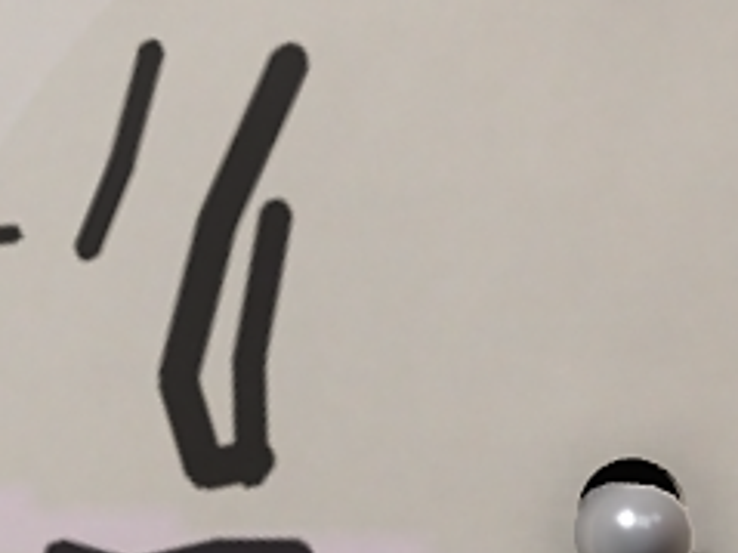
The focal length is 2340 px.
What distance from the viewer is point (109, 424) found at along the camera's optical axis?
0.156 meters

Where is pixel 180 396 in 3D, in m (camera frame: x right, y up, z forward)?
(-0.013, -0.008, 0.156)

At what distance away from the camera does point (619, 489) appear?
0.152m

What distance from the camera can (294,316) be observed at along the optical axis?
0.157 meters

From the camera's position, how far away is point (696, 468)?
0.159 m

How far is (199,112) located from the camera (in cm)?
15.8

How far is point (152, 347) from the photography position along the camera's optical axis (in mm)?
156

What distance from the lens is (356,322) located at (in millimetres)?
158

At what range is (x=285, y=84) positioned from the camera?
0.158m

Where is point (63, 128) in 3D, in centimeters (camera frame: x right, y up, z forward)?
(-2.1, 1.0, 15.7)

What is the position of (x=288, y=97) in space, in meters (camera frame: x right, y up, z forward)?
(-0.005, 0.012, 0.158)

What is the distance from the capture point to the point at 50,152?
15.7 cm
